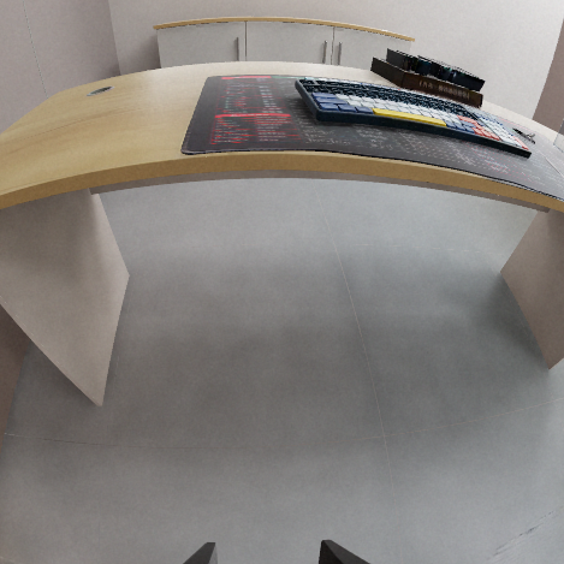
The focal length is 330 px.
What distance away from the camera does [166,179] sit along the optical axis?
0.866m

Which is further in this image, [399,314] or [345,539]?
[399,314]

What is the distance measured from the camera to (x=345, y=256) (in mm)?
1331

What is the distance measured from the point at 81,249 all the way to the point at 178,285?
43.3 centimetres

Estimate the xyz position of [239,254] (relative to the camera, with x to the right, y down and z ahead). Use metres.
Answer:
(-0.167, -0.112, 1.296)

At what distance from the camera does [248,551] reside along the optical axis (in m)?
0.600

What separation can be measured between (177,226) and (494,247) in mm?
1628

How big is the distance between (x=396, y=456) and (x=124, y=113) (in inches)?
39.92

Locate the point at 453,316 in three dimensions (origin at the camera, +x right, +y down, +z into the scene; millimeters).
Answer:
(681, 116, 1164)

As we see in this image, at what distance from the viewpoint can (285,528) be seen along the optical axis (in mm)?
649

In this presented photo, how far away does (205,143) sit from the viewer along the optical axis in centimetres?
31.5

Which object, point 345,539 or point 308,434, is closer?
point 345,539

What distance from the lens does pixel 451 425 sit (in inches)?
34.07

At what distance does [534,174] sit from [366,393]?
755 millimetres

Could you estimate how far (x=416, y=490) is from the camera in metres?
0.728

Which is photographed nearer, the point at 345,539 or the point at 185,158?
the point at 185,158

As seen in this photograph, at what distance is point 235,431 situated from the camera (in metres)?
0.822
